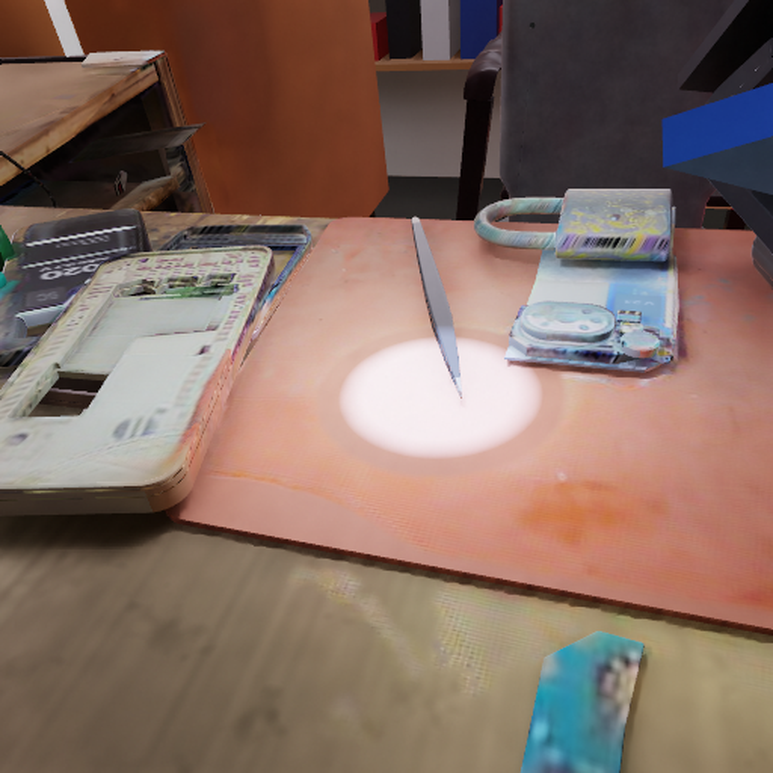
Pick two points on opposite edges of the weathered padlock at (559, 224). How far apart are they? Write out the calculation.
Physical span: about 7.4 cm
Edges: (474, 224), (671, 224)
Apparent span = 671 - 474 = 197 px
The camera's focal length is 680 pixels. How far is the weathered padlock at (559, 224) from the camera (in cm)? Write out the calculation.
Depth = focal length * physical span / apparent span = 680 * 7.4 / 197 = 25.5 cm
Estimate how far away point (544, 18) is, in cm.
52.3
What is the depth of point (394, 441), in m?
0.19
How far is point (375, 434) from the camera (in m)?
0.20
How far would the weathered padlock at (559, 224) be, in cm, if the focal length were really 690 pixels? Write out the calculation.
Depth = focal length * physical span / apparent span = 690 * 7.4 / 197 = 25.9 cm
